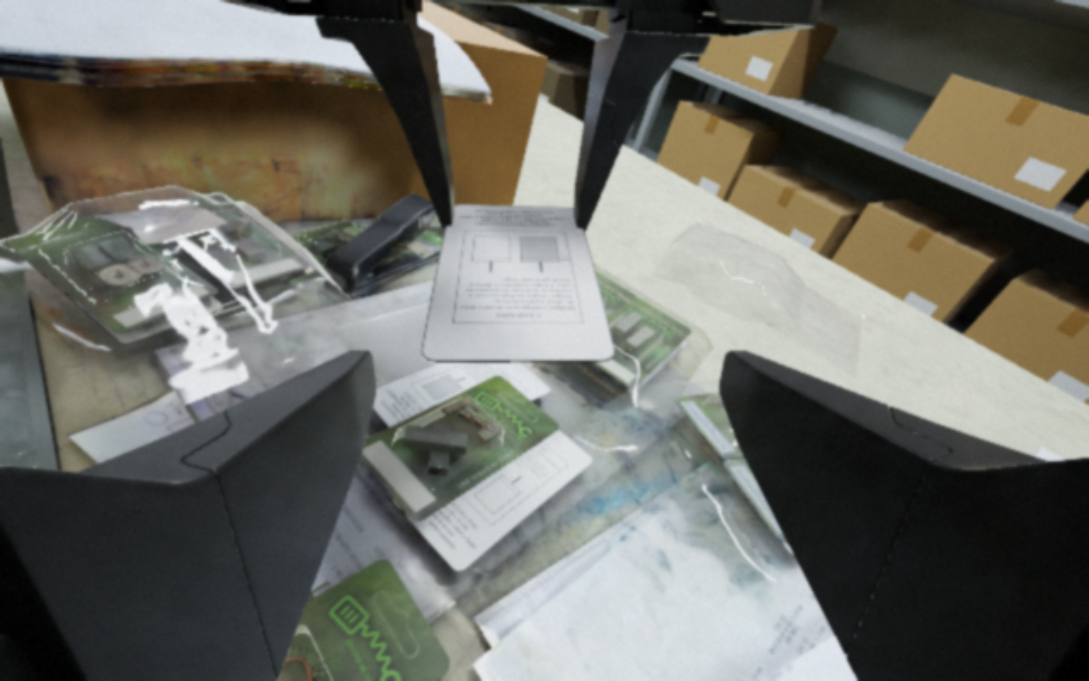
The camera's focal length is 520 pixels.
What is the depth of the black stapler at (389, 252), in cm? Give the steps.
Physical size: about 4.5 cm
Edge pixels: (371, 225), (404, 275)
Size in pixels = sqrt((404 - 371)^2 + (275 - 225)^2) = 60 px
Depth = focal length * physical size / size in pixels = 520 * 4.5 / 60 = 39.0 cm
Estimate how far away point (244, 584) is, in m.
0.065
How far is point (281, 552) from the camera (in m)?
0.074
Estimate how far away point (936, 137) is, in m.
1.592
